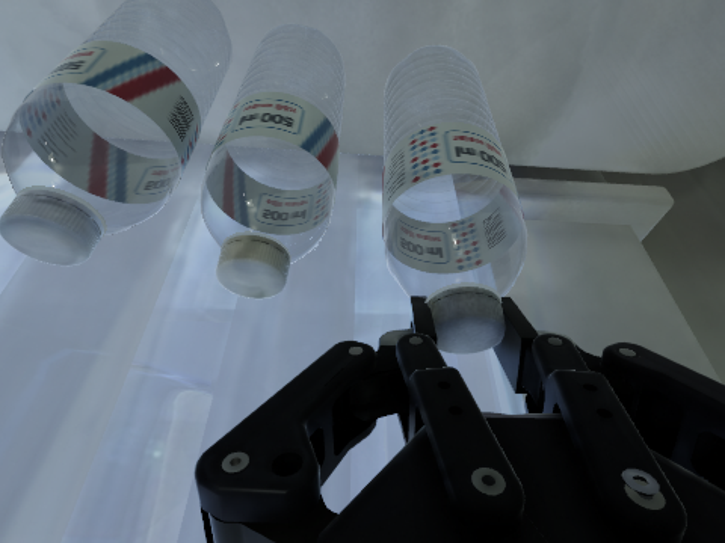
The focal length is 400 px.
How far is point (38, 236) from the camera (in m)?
0.146
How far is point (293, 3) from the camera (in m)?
0.258
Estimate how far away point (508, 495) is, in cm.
6.5
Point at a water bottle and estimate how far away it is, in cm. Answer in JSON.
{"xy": [470, 204], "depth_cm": 15.2}
